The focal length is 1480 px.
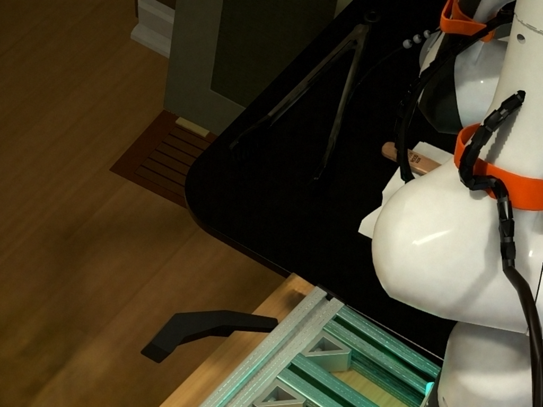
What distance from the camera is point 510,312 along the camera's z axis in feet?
3.625

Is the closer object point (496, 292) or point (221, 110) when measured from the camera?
point (496, 292)

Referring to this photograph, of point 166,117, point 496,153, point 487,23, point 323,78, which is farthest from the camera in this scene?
point 166,117

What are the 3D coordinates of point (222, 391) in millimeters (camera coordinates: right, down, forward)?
(-48, 185, 1455)

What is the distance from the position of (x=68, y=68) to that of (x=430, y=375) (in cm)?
157.1

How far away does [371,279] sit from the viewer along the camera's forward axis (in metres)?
1.662

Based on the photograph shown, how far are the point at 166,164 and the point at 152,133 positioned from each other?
8.1 cm

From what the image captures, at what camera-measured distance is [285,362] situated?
147.9cm

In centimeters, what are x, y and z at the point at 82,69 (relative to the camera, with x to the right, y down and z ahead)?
(-36.8, -26.1, 287.7)

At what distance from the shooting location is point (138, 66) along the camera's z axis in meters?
2.886

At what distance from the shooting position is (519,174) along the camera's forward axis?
106.1 cm

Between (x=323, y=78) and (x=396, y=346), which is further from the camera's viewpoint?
(x=323, y=78)

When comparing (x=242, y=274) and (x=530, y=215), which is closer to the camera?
(x=530, y=215)

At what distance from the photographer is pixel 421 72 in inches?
54.35

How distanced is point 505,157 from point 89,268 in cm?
158.6

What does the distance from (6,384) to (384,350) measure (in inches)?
42.48

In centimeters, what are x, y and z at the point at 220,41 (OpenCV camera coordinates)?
(-9.2, -29.1, 265.6)

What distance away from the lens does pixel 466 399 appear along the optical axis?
1222 mm

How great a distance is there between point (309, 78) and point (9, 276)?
0.924 meters

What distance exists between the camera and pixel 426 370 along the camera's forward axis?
4.847 ft

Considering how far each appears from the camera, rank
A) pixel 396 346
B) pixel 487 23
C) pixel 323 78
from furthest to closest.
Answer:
pixel 323 78 → pixel 396 346 → pixel 487 23

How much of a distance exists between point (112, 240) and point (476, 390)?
147.9cm

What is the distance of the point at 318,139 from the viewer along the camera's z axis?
179.4 cm
